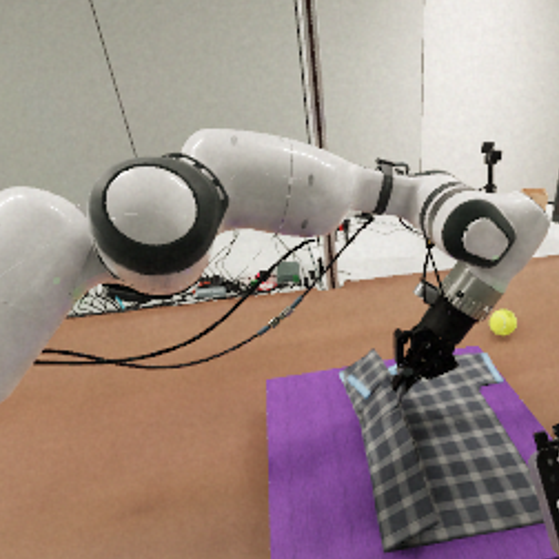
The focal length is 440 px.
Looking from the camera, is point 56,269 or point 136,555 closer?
point 56,269

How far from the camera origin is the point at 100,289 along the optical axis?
1.69 meters

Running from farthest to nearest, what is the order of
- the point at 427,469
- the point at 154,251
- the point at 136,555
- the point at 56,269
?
the point at 136,555, the point at 427,469, the point at 56,269, the point at 154,251

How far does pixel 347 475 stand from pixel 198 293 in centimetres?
95.5

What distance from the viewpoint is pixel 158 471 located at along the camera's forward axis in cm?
84.3

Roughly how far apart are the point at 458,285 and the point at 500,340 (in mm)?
539

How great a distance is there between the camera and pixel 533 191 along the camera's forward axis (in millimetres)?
1944

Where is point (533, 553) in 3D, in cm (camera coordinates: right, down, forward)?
(33.0, 36.0, 47.9)

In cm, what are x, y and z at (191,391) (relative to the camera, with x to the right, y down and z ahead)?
(-18.3, 26.9, 105.2)

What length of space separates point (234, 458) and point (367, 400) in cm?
27.8

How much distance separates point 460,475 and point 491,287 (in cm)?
29.5

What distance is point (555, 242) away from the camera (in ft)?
5.13

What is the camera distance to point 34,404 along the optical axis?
3.627 ft

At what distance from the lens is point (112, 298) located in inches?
62.66

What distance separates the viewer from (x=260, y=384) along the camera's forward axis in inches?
40.56

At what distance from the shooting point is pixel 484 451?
2.086 feet

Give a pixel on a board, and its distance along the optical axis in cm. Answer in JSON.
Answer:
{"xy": [331, 537], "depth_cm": 56.7}

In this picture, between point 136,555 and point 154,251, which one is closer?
point 154,251
